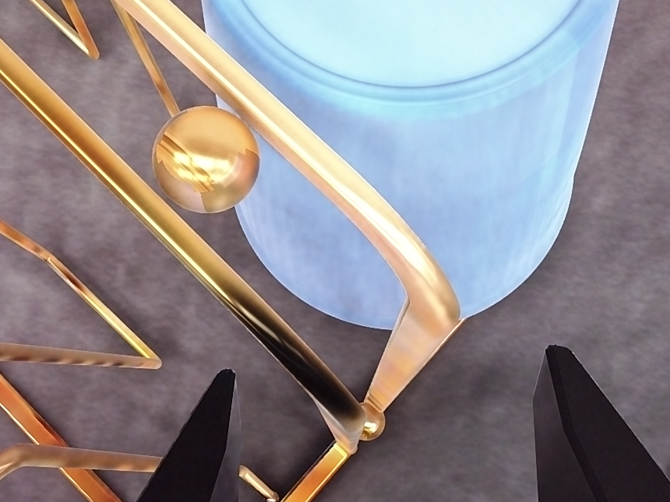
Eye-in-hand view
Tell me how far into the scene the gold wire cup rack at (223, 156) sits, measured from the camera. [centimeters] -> about 7.5 centimetres
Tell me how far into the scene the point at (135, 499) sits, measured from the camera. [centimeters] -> about 23.9 centimetres
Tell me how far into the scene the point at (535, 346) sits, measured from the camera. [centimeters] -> about 24.5 centimetres
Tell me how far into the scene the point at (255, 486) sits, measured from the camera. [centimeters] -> about 23.4 centimetres
